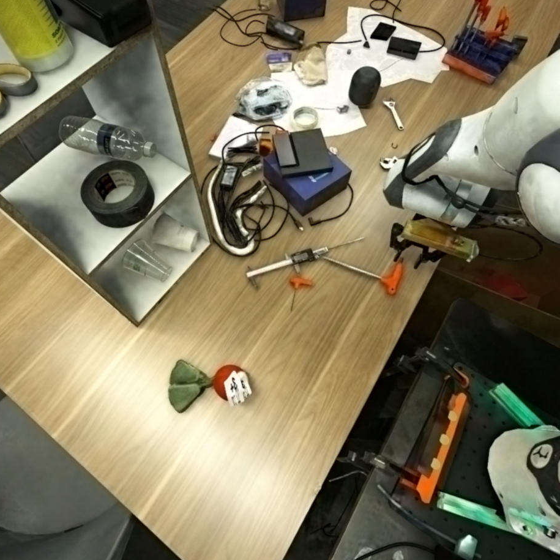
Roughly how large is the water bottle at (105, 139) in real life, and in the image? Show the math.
Real size ≈ 17.6 cm
Edges: (60, 128), (141, 148)
Apparent size = sqrt((141 - 60)^2 + (148 - 128)^2) = 83 px
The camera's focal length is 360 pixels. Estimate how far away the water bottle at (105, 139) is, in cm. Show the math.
Depth = focal length * real size / apparent size = 360 * 17.6 / 83 = 76.3 cm
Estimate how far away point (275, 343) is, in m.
0.902
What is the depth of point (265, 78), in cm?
130.4
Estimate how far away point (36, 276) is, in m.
1.012
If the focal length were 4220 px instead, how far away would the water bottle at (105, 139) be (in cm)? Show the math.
Depth = focal length * real size / apparent size = 4220 * 17.6 / 83 = 894.8 cm
